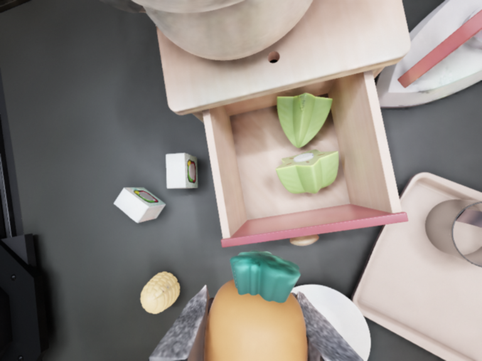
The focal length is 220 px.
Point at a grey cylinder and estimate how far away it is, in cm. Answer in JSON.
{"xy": [444, 225], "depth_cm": 18.8}
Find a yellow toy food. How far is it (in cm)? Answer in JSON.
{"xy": [155, 295], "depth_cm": 22.4}
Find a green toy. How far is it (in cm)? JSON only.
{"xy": [315, 174], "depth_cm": 17.4}
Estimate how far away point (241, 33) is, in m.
0.107
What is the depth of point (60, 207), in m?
0.289
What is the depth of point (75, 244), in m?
0.283
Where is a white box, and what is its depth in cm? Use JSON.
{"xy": [143, 202], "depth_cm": 23.0}
